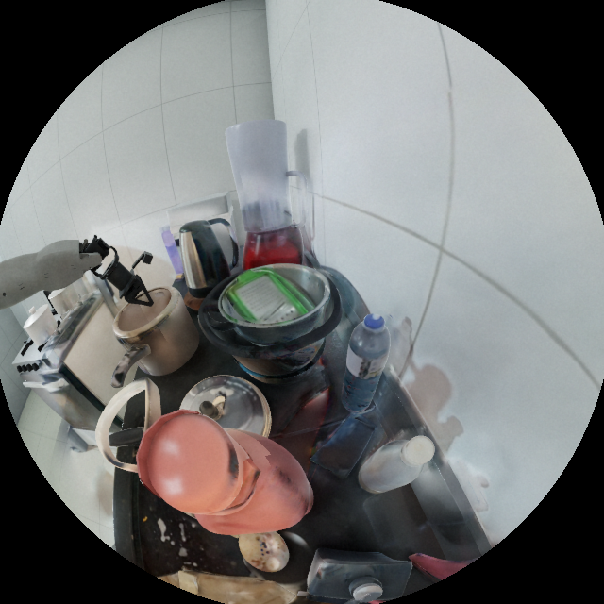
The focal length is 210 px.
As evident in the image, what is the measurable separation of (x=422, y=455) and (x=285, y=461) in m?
0.13

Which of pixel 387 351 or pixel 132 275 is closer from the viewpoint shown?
pixel 387 351

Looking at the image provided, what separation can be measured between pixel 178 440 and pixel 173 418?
1.8 cm

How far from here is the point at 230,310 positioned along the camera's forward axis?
46.1cm

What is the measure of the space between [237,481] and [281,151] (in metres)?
0.64

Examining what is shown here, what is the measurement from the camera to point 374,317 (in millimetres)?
275

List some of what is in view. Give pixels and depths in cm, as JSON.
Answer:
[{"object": "white plastic bottle", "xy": [388, 477], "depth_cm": 17.1}, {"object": "pressure cooker pot", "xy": [142, 336], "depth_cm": 35.3}, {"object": "blender jug", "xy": [266, 169], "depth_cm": 49.1}]

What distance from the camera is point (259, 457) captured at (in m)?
0.12

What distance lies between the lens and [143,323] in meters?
0.51

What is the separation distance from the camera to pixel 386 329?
282 mm

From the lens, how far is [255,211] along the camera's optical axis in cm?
57.3

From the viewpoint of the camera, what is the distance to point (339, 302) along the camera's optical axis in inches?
15.19

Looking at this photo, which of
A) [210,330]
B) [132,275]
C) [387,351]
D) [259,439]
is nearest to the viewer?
[259,439]

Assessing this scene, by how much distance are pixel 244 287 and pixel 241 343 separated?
12.8 centimetres

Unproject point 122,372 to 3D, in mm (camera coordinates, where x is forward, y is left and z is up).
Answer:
(278, 326, -127)

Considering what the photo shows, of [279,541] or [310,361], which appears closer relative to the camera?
[279,541]

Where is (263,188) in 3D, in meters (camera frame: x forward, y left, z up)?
(0.525, 0.105, 0.311)

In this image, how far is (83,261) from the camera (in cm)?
29.5
